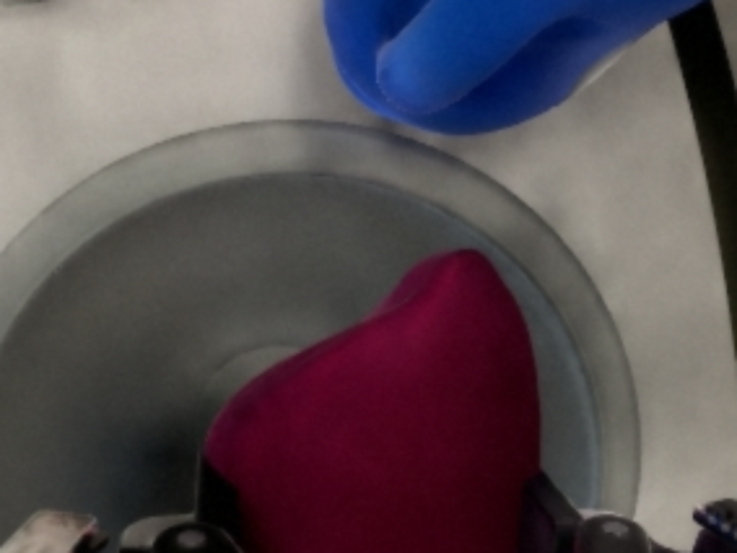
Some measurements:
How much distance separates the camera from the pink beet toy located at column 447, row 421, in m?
0.138 m
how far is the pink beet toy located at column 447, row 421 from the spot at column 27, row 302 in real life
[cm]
9.0 cm
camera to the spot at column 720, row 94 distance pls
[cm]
55.8 cm
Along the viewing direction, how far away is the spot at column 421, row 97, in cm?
10.4 cm
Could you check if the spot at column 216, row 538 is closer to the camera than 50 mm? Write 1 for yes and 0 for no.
0
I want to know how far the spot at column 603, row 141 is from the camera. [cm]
17.8 cm
